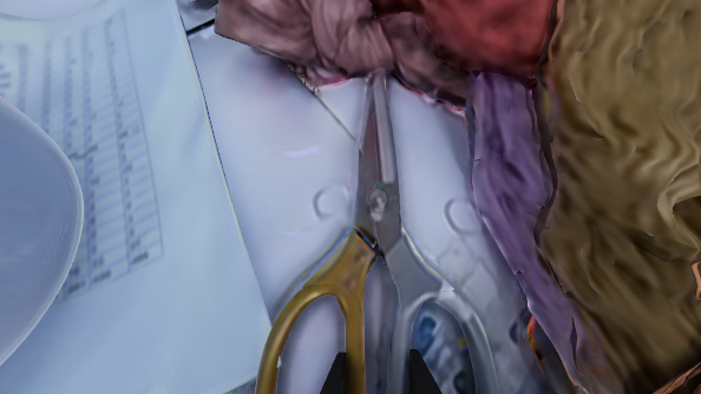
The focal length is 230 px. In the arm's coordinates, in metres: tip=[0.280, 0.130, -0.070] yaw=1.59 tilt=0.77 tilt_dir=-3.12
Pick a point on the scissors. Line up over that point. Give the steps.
Scissors: at (379, 210)
Going straight down, the gripper lands at: (376, 356)
Offset right in the image ≈ 0.001 m
Offset up in the image ≈ 0.066 m
Image right, in the arm's axes = (cos(yaw), sin(yaw)) = (cos(1.59), sin(1.59)) = (-0.019, 1.000)
Image up, in the arm's axes = (-sin(yaw), cos(yaw)) = (-1.000, -0.019)
Move = offset right × image right + offset up × image up = 0.001 × (-0.019, 1.000) + 0.066 × (-1.000, -0.019) = (-0.066, 0.000) m
Goal = tip + move = (0.280, 0.130) + (-0.066, 0.000) = (0.214, 0.130) m
Distance to move = √((-0.066)² + 0.000²) = 0.066 m
Lined up already (within 0.02 m)? 0.066 ≥ 0.02, so no
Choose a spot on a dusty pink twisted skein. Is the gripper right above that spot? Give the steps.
Dusty pink twisted skein: at (322, 23)
Going straight down, the gripper lands at: (376, 356)
Offset right in the image ≈ -0.029 m
Offset up in the image ≈ 0.168 m
Image right, in the arm's axes = (cos(yaw), sin(yaw)) = (cos(1.59), sin(1.59)) = (-0.019, 1.000)
Image up, in the arm's axes = (-sin(yaw), cos(yaw)) = (-1.000, -0.019)
Move = offset right × image right + offset up × image up = -0.029 × (-0.019, 1.000) + 0.168 × (-1.000, -0.019) = (-0.167, -0.032) m
Goal = tip + move = (0.280, 0.130) + (-0.167, -0.032) = (0.113, 0.098) m
Distance to move = √((-0.167)² + (-0.032)²) = 0.170 m
Lined up (within 0.02 m)? 0.170 ≥ 0.02, so no
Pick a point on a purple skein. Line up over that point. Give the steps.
Purple skein: at (495, 126)
Going straight down, the gripper lands at: (376, 356)
Offset right in the image ≈ 0.062 m
Offset up in the image ≈ 0.109 m
Image right, in the arm's axes = (cos(yaw), sin(yaw)) = (cos(1.59), sin(1.59)) = (-0.019, 1.000)
Image up, in the arm's axes = (-sin(yaw), cos(yaw)) = (-1.000, -0.019)
Move = offset right × image right + offset up × image up = 0.062 × (-0.019, 1.000) + 0.109 × (-1.000, -0.019) = (-0.110, 0.060) m
Goal = tip + move = (0.280, 0.130) + (-0.110, 0.060) = (0.170, 0.190) m
Distance to move = √((-0.110)² + 0.060²) = 0.125 m
Lined up already (within 0.02 m)? 0.125 ≥ 0.02, so no
